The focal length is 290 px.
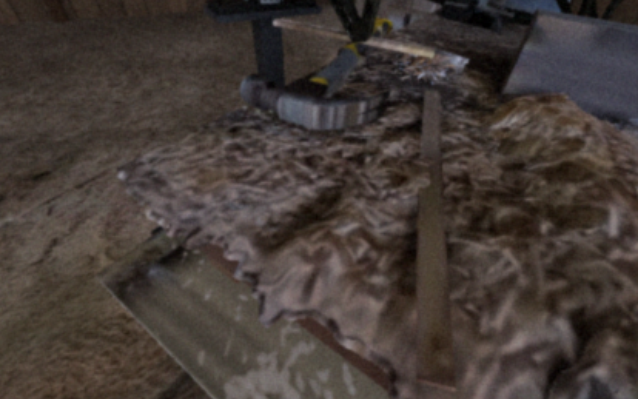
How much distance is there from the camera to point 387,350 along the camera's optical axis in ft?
0.456

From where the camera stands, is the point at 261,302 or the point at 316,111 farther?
the point at 316,111

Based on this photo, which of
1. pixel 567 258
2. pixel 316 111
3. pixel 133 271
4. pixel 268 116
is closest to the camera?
pixel 567 258

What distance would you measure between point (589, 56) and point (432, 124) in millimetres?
172

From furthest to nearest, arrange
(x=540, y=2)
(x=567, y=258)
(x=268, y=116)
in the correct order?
(x=540, y=2), (x=268, y=116), (x=567, y=258)

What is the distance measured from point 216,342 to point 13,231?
1.286m

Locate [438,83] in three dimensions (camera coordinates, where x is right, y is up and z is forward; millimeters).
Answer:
(155, 151, 344)

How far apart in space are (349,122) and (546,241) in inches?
6.88

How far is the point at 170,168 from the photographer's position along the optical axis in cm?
22.2

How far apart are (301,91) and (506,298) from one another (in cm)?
21.9

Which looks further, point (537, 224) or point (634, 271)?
point (537, 224)

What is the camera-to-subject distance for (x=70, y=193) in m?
1.241

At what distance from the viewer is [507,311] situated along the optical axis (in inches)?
5.34

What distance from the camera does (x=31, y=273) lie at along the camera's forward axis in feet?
3.257

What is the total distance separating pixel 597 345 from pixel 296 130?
23.3cm

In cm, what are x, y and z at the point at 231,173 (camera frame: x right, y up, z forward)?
(-6.2, 2.2, 21.7)

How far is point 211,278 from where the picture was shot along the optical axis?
1.092 ft

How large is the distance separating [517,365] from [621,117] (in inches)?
12.12

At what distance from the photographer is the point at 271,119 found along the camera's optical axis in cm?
27.7

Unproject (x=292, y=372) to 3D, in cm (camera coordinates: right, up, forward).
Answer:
(-2.1, -14.6, 27.4)

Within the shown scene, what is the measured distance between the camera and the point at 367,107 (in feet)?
0.858

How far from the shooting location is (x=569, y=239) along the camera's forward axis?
5.96 inches

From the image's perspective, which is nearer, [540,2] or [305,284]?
[305,284]
